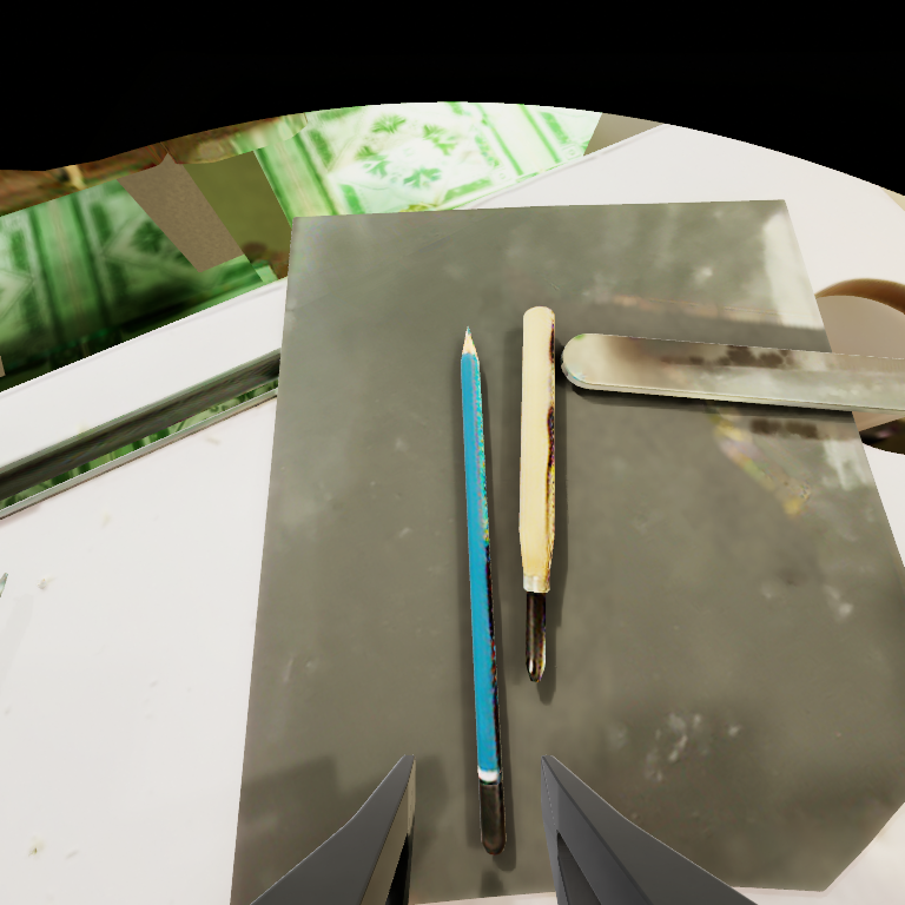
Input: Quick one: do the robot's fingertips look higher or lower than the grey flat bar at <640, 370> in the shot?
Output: lower
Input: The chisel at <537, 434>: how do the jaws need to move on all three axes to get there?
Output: right 0.025 metres; up 0.090 metres; forward 0.043 metres
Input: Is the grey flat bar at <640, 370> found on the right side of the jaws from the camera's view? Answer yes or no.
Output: yes
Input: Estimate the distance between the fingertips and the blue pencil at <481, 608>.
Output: 0.045 metres
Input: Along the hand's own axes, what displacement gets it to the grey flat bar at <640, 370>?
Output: right 0.070 metres; up 0.116 metres; forward 0.058 metres
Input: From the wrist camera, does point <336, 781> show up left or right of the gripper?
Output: left
